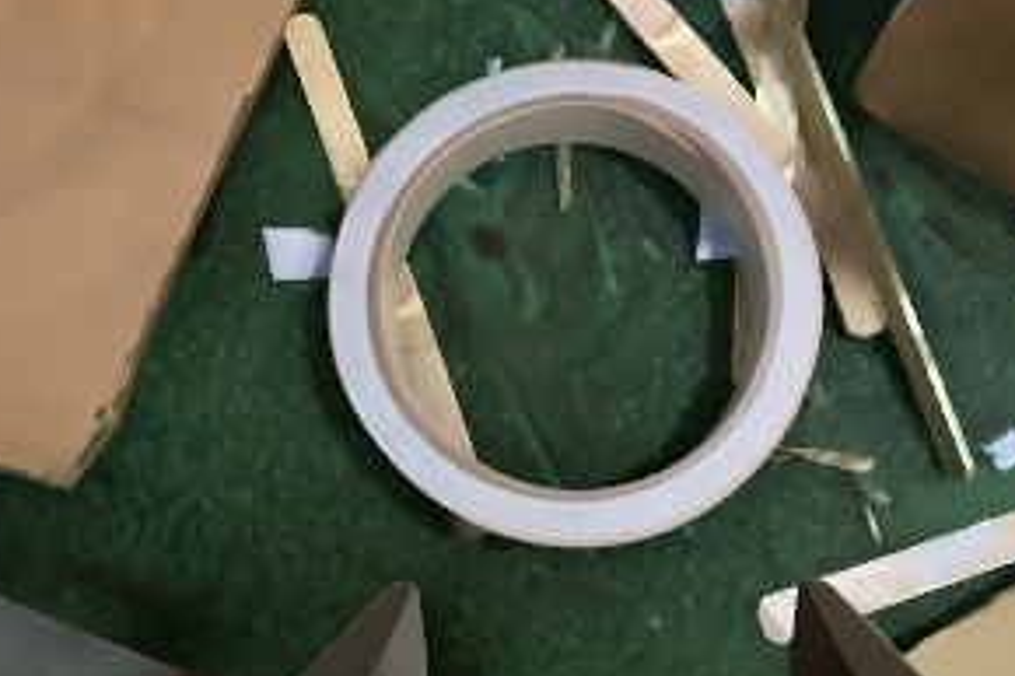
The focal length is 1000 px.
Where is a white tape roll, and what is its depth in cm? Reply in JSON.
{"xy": [649, 113], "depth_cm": 20.7}
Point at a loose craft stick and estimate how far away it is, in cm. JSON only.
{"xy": [848, 278], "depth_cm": 22.2}
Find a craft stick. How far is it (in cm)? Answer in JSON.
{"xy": [929, 572], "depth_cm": 21.0}
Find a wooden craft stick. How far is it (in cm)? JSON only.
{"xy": [824, 117], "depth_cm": 21.9}
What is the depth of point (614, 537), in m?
0.188
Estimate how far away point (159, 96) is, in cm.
21.4
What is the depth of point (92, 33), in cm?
21.5
